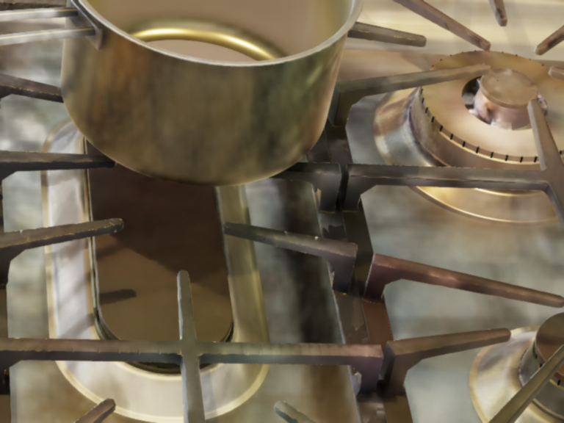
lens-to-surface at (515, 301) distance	1.3 m
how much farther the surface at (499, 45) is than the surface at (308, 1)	0.2 m
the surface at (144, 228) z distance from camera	1.3 m
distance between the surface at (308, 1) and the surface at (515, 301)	0.2 m
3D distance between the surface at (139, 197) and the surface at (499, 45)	0.3 m
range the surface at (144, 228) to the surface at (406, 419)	0.2 m
